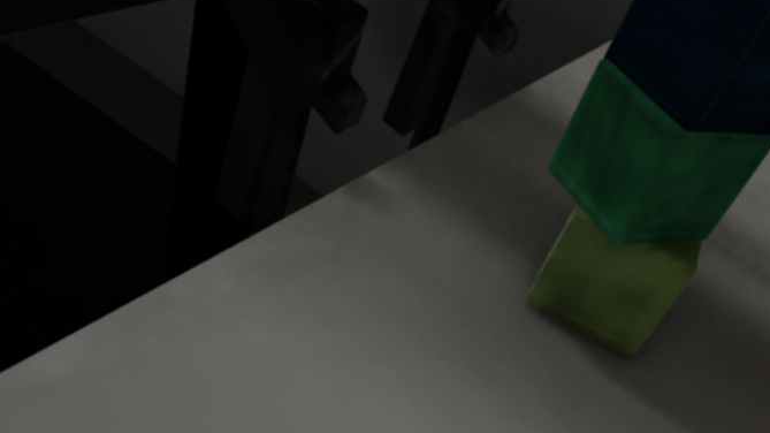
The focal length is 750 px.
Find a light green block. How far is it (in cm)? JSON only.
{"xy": [647, 278], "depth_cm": 31.5}
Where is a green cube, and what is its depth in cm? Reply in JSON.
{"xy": [607, 141], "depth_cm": 29.9}
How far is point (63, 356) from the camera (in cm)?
25.6
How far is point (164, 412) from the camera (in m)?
0.25
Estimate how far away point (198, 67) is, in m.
0.55
